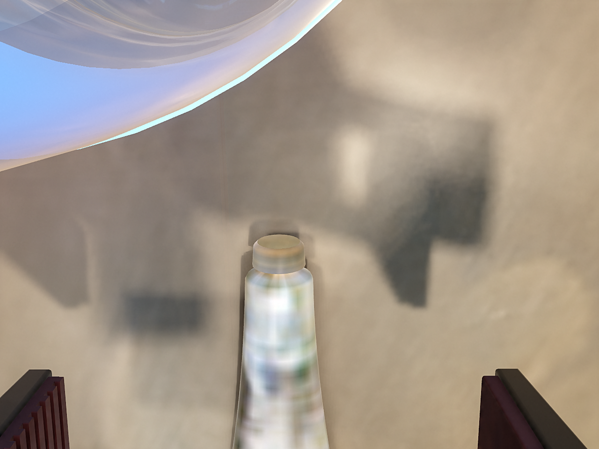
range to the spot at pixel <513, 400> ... 13.1 centimetres.
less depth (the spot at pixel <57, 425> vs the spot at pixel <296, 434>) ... The spot at pixel <57, 425>.
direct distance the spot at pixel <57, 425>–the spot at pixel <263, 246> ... 6.5 centimetres.
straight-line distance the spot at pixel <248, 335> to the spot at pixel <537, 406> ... 8.0 centimetres.
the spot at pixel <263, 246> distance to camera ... 17.8 centimetres.
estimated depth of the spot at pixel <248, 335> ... 18.4 centimetres.
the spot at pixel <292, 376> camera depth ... 18.6 centimetres.
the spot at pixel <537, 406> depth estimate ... 12.7 centimetres.
